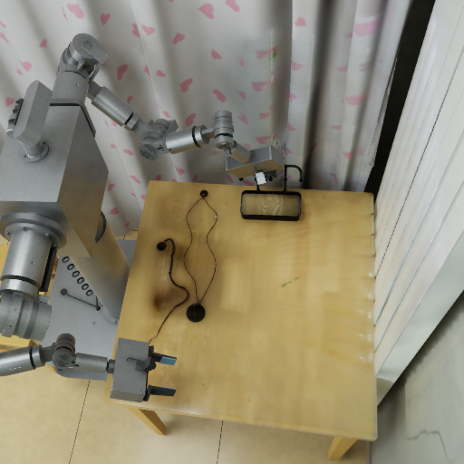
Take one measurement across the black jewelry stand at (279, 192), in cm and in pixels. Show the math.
True size ≈ 18.9 cm
Opposite edges: (243, 191), (299, 193)
Size in the image = sqrt((299 - 243)^2 + (193 - 191)^2) = 56 px
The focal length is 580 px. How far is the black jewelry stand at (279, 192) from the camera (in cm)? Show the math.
Distance from the camera = focal length * true size / size in the image = 580 * 18.9 / 56 = 195.8 cm
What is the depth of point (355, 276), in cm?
181.7
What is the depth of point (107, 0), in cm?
163.4
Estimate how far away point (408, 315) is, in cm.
125.5
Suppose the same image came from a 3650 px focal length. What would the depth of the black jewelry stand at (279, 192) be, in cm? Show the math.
Distance from the camera = focal length * true size / size in the image = 3650 * 18.9 / 56 = 1231.9 cm
